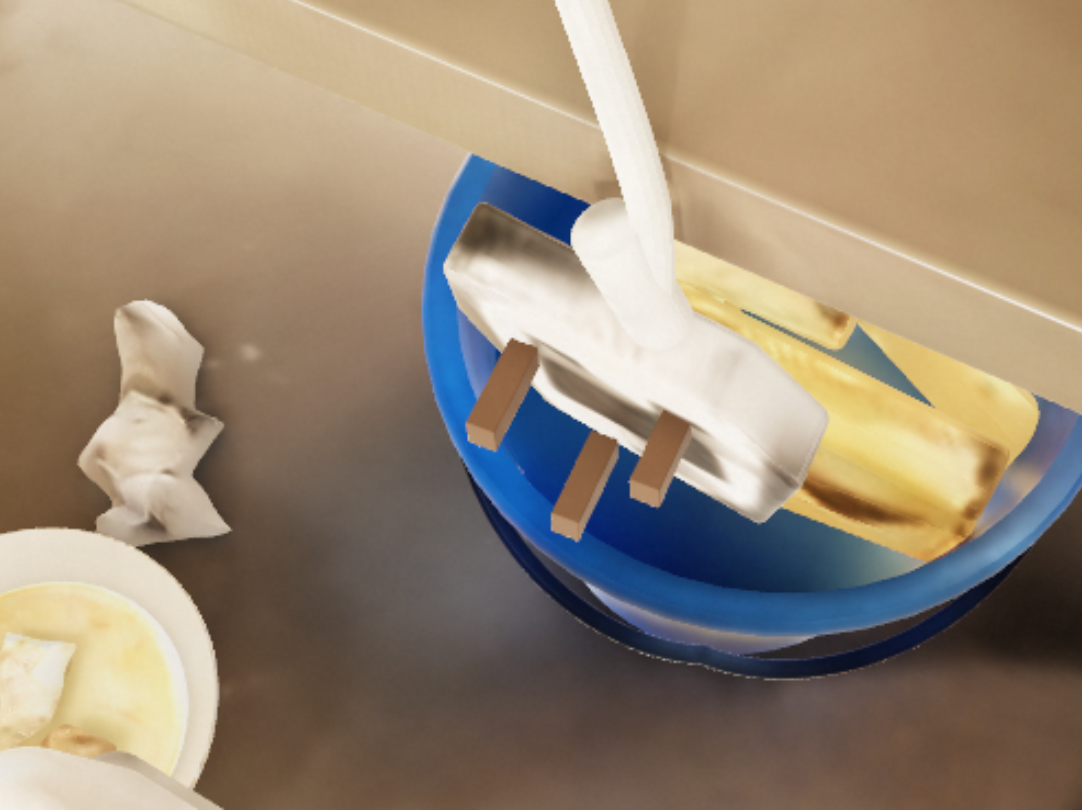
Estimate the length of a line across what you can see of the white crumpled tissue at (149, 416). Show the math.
Physical span ~ 12.5 cm
Endpoints: (142, 300), (157, 541)
Span in pixels = sqrt((157 - 142)**2 + (541 - 300)**2) = 241 px
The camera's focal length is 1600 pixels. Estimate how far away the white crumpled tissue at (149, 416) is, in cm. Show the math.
Distance from the camera = focal length * physical span / span in pixels = 1600 * 12.5 / 241 = 83.0 cm
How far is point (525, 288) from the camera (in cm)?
28.0
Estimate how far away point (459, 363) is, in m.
0.615
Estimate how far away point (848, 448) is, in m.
0.627
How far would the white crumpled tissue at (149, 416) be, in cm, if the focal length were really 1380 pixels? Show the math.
Distance from the camera = focal length * physical span / span in pixels = 1380 * 12.5 / 241 = 71.6 cm
